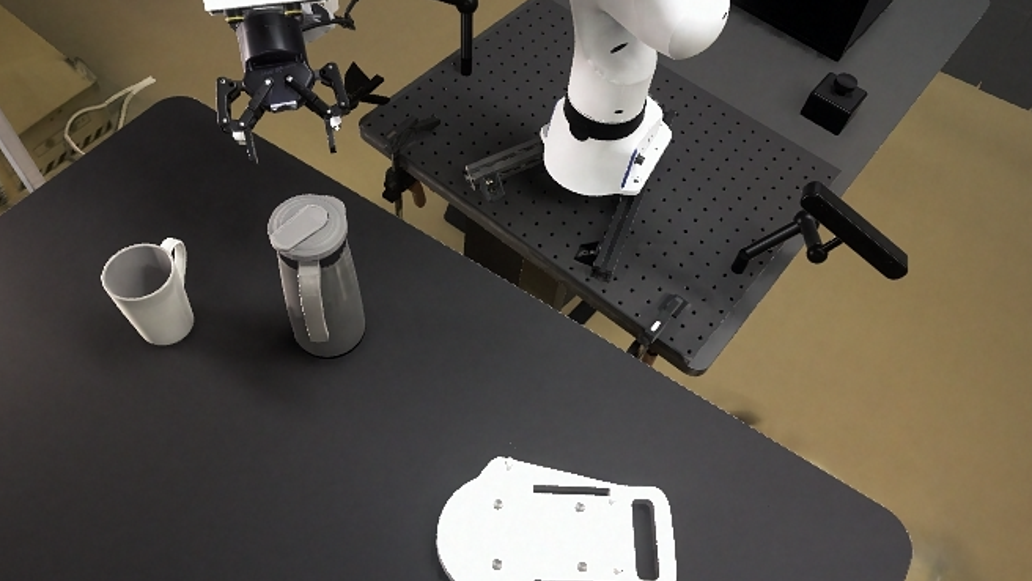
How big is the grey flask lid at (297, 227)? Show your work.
True size ≈ 8.8 cm
Edge pixels: (267, 227), (347, 227)
Size in the image = 347 - 267 = 80 px
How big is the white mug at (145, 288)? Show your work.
True size ≈ 13.5 cm
Edge pixels: (141, 244), (152, 343)
Size in the image = sqrt((152 - 141)^2 + (343 - 244)^2) = 100 px
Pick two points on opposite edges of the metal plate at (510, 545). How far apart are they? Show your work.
True size ≈ 28.3 cm
Edge pixels: (437, 549), (670, 514)
Size in the image = sqrt((670 - 437)^2 + (549 - 514)^2) = 236 px
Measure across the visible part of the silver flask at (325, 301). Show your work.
True size ≈ 9.0 cm
Edge pixels: (288, 309), (360, 294)
Size in the image = sqrt((360 - 288)^2 + (309 - 294)^2) = 74 px
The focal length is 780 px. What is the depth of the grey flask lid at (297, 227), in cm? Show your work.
Distance from the camera = focal length * true size / size in the image = 780 * 8.8 / 80 = 85.8 cm
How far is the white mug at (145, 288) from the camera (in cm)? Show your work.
Distance from the camera = focal length * true size / size in the image = 780 * 13.5 / 100 = 105.3 cm
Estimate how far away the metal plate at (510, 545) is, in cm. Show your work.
Distance from the camera = focal length * true size / size in the image = 780 * 28.3 / 236 = 93.5 cm
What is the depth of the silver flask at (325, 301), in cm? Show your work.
Distance from the camera = focal length * true size / size in the image = 780 * 9.0 / 74 = 94.9 cm
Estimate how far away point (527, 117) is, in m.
1.327
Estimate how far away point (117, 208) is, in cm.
115.3
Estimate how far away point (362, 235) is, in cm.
116.4
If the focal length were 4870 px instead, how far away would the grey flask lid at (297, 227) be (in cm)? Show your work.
Distance from the camera = focal length * true size / size in the image = 4870 * 8.8 / 80 = 535.7 cm
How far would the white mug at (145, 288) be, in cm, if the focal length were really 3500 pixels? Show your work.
Distance from the camera = focal length * true size / size in the image = 3500 * 13.5 / 100 = 472.5 cm
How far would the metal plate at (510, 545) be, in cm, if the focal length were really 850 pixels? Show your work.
Distance from the camera = focal length * true size / size in the image = 850 * 28.3 / 236 = 101.9 cm
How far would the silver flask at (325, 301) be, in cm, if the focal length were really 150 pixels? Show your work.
Distance from the camera = focal length * true size / size in the image = 150 * 9.0 / 74 = 18.2 cm
